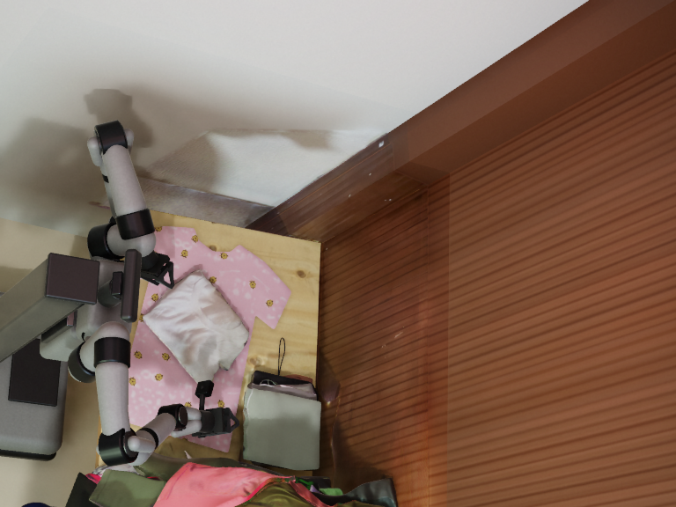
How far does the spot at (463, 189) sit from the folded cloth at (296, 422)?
0.86 m
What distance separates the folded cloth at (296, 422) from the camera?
4.36 m
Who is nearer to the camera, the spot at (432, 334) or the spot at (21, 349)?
the spot at (432, 334)
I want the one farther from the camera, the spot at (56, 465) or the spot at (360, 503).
the spot at (56, 465)
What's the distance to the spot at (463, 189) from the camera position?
3.98 m
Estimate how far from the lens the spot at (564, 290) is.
3.51 m
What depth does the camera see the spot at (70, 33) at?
3.71 m
